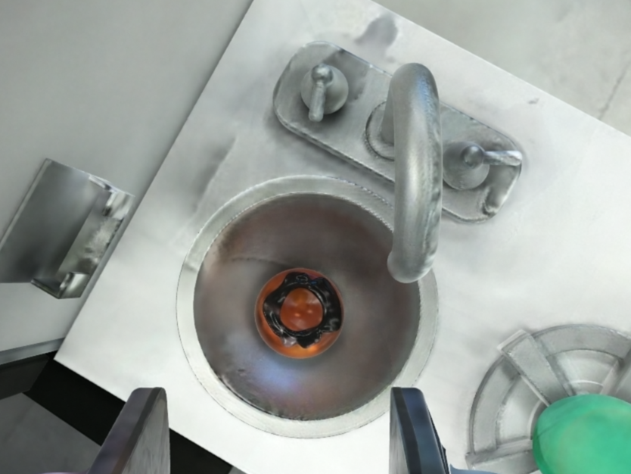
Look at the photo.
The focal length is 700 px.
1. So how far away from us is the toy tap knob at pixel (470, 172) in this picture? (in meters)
I'd estimate 0.393 m.
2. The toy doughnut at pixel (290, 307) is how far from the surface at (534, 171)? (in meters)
Just about 0.179 m.
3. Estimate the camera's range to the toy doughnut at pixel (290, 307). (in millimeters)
Estimated at 467 mm.
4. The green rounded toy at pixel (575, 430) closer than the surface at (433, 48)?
Yes
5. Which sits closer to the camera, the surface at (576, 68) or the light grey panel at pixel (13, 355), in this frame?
The light grey panel at pixel (13, 355), by the look of it.
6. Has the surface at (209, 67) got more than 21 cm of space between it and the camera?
Yes
